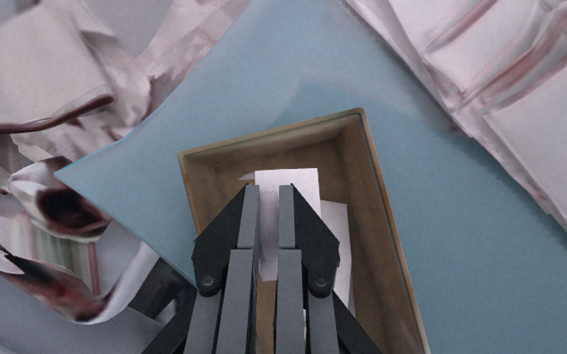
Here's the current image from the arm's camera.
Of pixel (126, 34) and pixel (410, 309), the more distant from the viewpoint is pixel (126, 34).
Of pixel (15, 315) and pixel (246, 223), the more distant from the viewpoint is pixel (15, 315).
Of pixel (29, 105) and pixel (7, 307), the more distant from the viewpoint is pixel (29, 105).
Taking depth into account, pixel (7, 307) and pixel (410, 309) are 637mm apart.
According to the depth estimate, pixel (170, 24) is 767mm from the camera.
